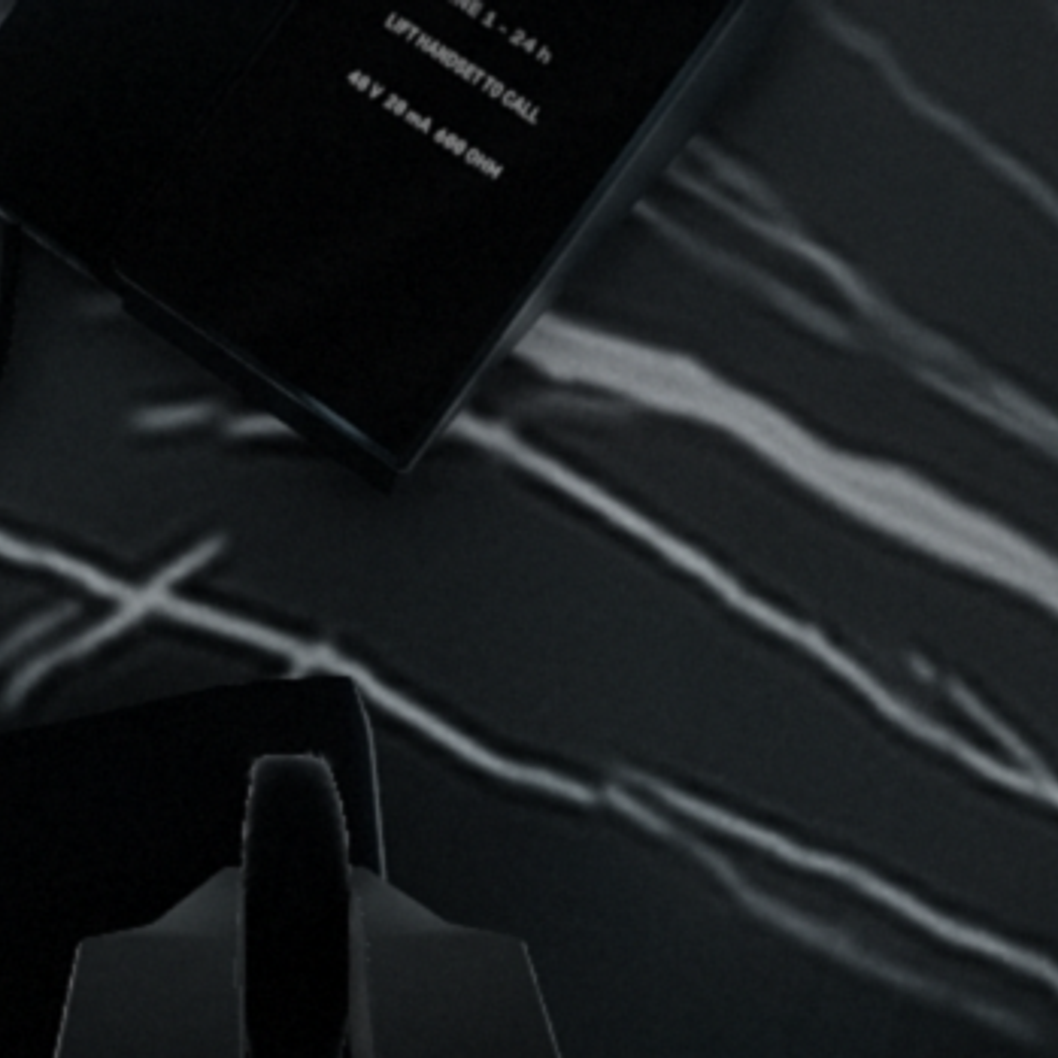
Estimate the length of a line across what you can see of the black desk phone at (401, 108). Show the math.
Physical size ≈ 8.0 cm
Endpoints: (287, 12), (585, 263)
Apparent size = √((585 - 287)² + (263 - 12)²) = 390 px
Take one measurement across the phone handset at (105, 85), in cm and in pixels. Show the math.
Physical size ≈ 4.6 cm
Endpoints: (3, 20), (193, 141)
Apparent size = √((193 - 3)² + (141 - 20)²) = 225 px
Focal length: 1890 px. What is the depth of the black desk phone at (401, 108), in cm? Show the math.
Distance from the camera = focal length × physical size / apparent size = 1890 × 8.0 / 390 = 38.8 cm
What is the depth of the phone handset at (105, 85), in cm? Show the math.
Distance from the camera = focal length × physical size / apparent size = 1890 × 4.6 / 225 = 38.6 cm
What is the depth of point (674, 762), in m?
0.365
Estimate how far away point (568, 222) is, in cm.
35.3
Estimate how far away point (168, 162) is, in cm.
36.3
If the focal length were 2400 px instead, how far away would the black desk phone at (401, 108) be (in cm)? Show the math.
Distance from the camera = focal length × physical size / apparent size = 2400 × 8.0 / 390 = 49.2 cm
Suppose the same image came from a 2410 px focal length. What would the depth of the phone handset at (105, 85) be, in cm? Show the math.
Distance from the camera = focal length × physical size / apparent size = 2410 × 4.6 / 225 = 49.3 cm
